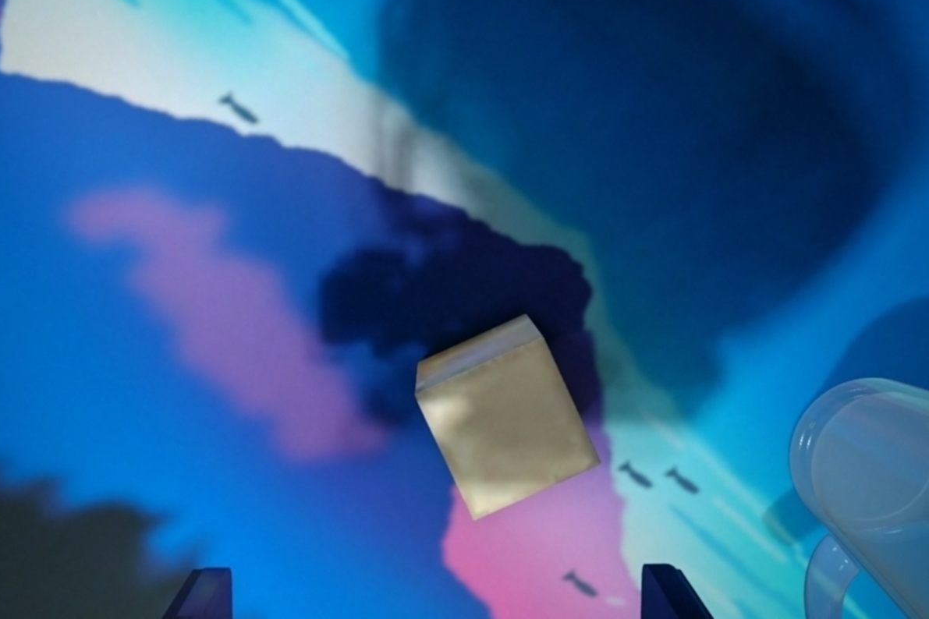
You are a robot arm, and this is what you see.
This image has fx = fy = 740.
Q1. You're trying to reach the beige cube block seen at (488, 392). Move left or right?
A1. Right for the beige cube block seen at (488, 392).

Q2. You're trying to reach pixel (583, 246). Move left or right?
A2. Right for pixel (583, 246).

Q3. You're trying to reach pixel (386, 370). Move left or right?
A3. Left for pixel (386, 370).

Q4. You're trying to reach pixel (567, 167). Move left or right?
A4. Right for pixel (567, 167).

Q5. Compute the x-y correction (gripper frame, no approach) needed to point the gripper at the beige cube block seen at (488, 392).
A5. Shift 1.9 centimetres right and 1.7 centimetres up.

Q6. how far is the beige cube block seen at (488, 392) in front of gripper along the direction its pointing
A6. 9.6 centimetres forward.

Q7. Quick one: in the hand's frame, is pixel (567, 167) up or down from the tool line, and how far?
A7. It's 9.8 centimetres up.

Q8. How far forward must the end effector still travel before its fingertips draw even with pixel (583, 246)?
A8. Around 14.7 centimetres to go.

